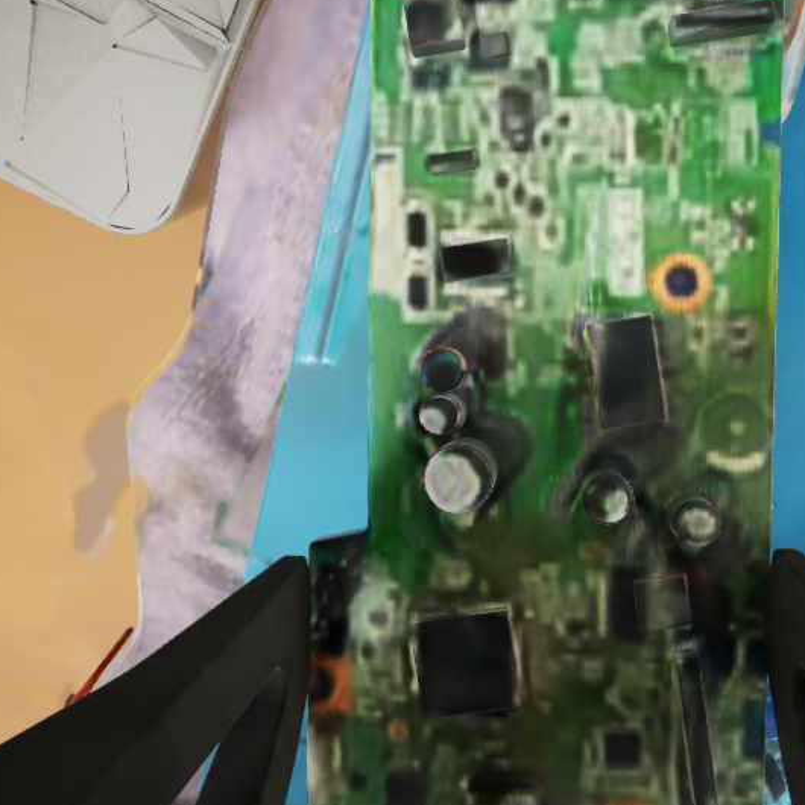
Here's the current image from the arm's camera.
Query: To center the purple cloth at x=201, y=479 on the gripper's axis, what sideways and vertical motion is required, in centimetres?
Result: left: 8.3, down: 4.3
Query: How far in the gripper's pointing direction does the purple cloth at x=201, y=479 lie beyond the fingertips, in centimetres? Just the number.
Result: 8.0
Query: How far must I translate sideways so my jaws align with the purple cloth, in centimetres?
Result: left: 8.3
